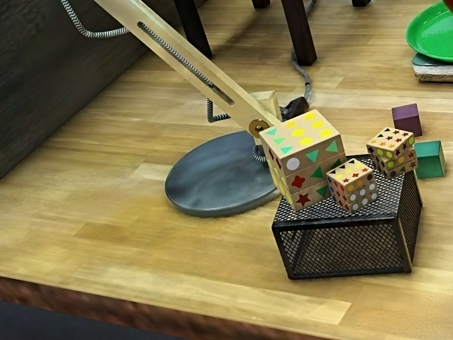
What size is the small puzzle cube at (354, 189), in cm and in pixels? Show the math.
Actual size ≈ 4.1 cm
Edges: (341, 164), (364, 206)
Size in the image = sqrt((364 - 341)^2 + (206 - 164)^2) = 48 px
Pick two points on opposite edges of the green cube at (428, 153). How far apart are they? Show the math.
Actual size ≈ 3.6 cm
Edges: (427, 141), (431, 178)
Size in the image = sqrt((431 - 427)^2 + (178 - 141)^2) = 37 px
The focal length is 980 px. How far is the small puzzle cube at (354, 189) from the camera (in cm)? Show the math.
Depth = focal length * actual size / size in the image = 980 * 4.1 / 48 = 83.7 cm
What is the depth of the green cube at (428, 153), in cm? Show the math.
Depth = focal length * actual size / size in the image = 980 * 3.6 / 37 = 95.4 cm
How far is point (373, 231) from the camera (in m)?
0.81
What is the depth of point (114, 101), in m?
1.25
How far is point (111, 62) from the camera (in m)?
1.30
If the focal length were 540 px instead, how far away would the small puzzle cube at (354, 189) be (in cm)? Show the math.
Depth = focal length * actual size / size in the image = 540 * 4.1 / 48 = 46.1 cm
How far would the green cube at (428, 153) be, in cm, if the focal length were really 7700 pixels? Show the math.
Depth = focal length * actual size / size in the image = 7700 * 3.6 / 37 = 749.2 cm
